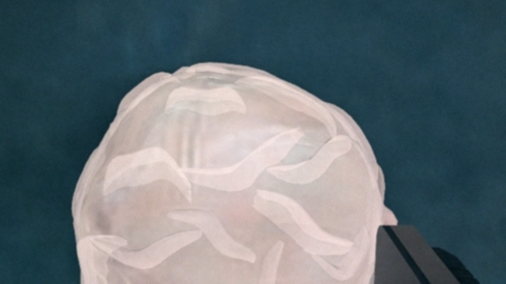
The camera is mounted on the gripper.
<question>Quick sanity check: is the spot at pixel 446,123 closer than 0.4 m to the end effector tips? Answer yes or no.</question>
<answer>yes</answer>
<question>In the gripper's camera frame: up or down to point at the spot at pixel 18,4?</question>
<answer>up</answer>
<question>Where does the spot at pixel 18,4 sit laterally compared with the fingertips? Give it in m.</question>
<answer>left: 0.082 m</answer>
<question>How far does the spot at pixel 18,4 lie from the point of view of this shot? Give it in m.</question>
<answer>0.300 m</answer>
